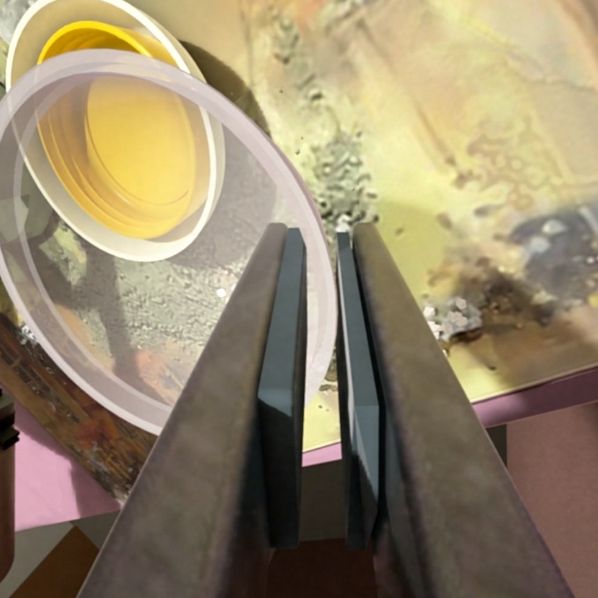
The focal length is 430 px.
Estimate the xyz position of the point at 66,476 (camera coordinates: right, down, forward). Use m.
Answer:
(-0.182, 0.138, 0.339)

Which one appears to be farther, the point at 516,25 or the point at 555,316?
the point at 555,316

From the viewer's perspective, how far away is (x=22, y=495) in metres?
0.39

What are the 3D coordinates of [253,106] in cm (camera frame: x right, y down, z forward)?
(-1.5, -6.3, 14.2)

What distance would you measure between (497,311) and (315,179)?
7.5 centimetres

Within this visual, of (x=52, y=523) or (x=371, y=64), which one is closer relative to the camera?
(x=371, y=64)

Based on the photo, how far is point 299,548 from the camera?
1.58m

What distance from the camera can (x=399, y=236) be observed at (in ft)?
0.48

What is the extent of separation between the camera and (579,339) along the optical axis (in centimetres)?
13.8

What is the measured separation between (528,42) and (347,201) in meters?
0.06

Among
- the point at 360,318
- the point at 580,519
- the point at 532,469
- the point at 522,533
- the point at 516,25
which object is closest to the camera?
the point at 522,533

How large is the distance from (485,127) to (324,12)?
0.06m

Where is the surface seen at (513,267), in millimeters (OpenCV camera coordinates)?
(67, -10, 136)

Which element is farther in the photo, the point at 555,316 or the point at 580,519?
the point at 580,519

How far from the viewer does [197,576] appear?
0.02 m

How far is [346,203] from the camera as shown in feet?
0.48

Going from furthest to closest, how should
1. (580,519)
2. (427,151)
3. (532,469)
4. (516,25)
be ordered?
(532,469) > (580,519) > (427,151) > (516,25)

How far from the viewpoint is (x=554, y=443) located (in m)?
0.47

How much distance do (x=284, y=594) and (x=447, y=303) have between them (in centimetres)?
162.7

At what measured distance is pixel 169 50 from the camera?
0.12 metres

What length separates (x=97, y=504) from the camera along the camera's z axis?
0.34 m

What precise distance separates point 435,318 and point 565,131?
2.69 inches

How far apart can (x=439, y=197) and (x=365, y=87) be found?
1.56 inches
